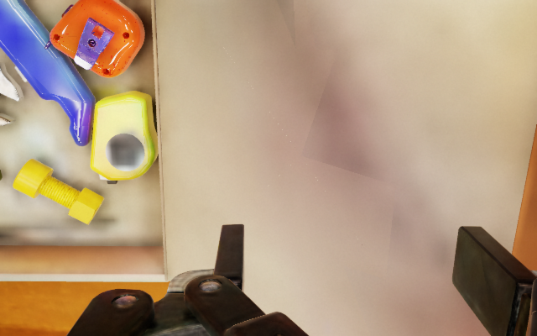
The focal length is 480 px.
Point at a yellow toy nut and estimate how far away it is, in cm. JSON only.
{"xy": [91, 205], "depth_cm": 39.6}
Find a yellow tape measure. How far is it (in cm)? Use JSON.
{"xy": [122, 159], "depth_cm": 38.2}
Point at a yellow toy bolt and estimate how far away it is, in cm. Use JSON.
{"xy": [29, 180], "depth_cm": 38.4}
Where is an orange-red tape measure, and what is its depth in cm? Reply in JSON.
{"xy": [79, 34], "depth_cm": 34.6}
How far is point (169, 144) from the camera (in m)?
0.351
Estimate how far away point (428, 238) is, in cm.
25.3
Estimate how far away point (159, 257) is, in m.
0.415
